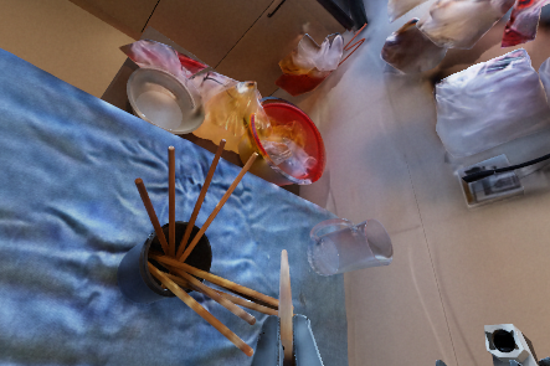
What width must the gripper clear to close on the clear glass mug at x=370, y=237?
approximately 10.3 centimetres
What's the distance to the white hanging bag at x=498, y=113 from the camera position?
approximately 57.4 centimetres
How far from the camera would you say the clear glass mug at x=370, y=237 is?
approximately 59.3 centimetres
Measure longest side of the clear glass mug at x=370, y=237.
approximately 16.9 centimetres
